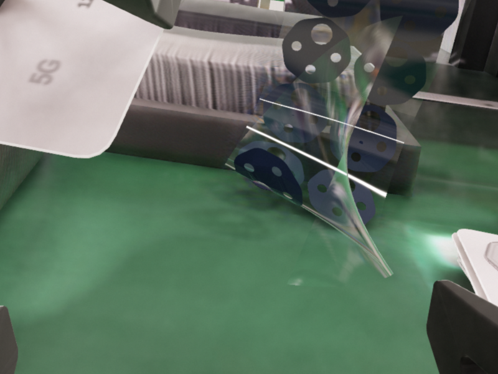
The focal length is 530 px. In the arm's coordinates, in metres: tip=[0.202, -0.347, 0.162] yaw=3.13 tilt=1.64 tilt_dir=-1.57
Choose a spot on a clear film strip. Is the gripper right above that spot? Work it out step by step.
Clear film strip: pixel (342, 55)
Where the gripper would land: below the image
Gap right in the image: about 0.059 m
Gap up in the image: about 0.156 m
Image right, in the arm's axes = (cos(yaw), sin(yaw)) = (cos(3.13), sin(3.13)) = (-1.000, 0.012)
Image up, in the arm's axes = (-sin(yaw), cos(yaw)) = (-0.012, -1.000)
Move = gap right * image right + gap up * image up = 0.059 * (-1.000, 0.012) + 0.156 * (-0.012, -1.000) = (-0.061, -0.155) m
Target = tip + move = (0.202, -0.347) + (-0.061, -0.155) = (0.141, -0.502) m
Distance to move = sqrt((-0.061)^2 + (-0.155)^2) = 0.167 m
Lined up (within 0.02 m)? 0.167 >= 0.02, so no
